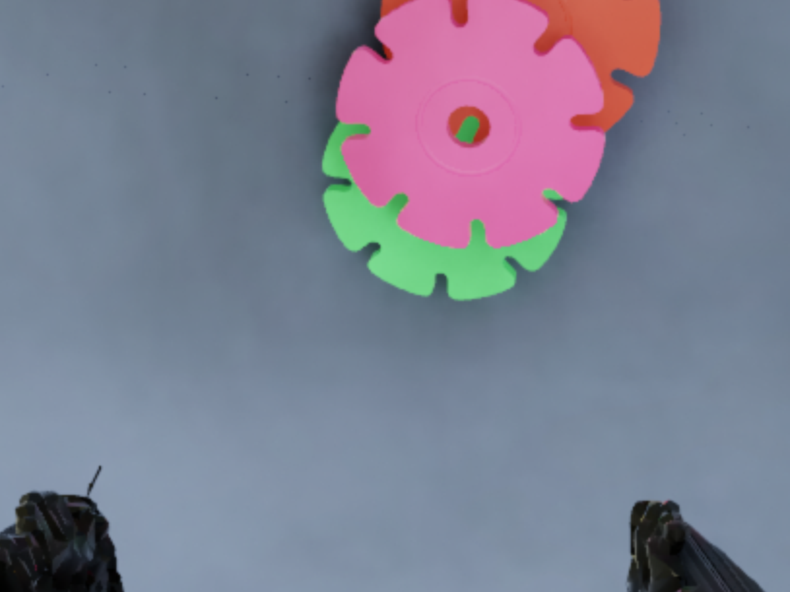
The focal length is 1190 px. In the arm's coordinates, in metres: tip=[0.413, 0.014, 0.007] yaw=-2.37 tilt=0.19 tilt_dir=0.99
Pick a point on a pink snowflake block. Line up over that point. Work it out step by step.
Pink snowflake block: at (451, 55)
Where the gripper would land: (473, 213)
Error right in the image ≈ -0.005 m
Error up in the image ≈ 0.020 m
Image right, in the arm's axes = (cos(yaw), sin(yaw)) = (cos(-2.37), sin(-2.37)) = (-0.717, -0.697)
Image up, in the arm's axes = (-sin(yaw), cos(yaw)) = (0.697, -0.717)
Move = error right × image right + error up × image up = -0.005 × (-0.717, -0.697) + 0.020 × (0.697, -0.717) = (0.018, -0.011) m
Target = tip + move = (0.413, 0.014) + (0.018, -0.011) = (0.431, 0.003) m
Length of the move = √(0.018² + (-0.011)²) = 0.021 m
Lined up already (within 0.02 m)? 0.021 ≥ 0.02, so no
